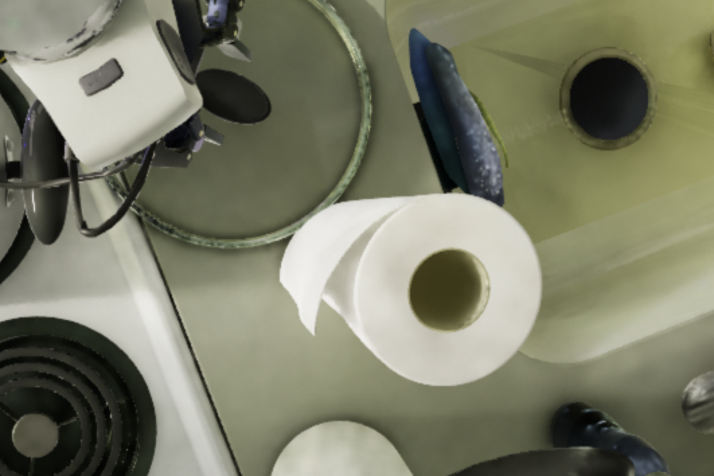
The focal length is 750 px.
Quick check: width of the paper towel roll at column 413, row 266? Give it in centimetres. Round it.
about 9 cm
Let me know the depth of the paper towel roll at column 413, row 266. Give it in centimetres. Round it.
about 35 cm
